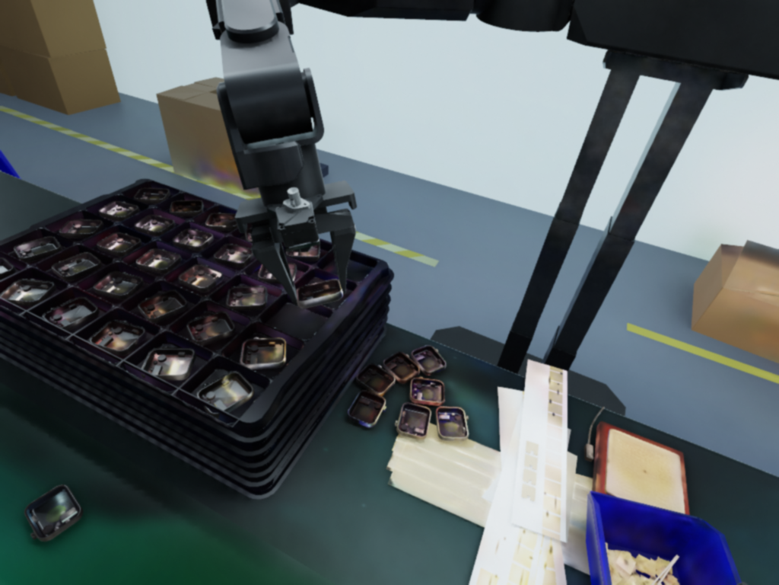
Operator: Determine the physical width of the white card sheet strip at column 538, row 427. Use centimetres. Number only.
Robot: 5.9
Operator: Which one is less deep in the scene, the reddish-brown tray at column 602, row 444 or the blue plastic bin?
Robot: blue plastic bin
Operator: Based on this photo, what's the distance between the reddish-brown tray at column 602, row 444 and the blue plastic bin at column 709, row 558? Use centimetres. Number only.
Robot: 14.4
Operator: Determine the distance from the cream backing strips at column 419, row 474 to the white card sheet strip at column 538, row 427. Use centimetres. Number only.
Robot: 16.5
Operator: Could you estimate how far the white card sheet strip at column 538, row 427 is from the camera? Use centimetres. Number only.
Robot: 54.4
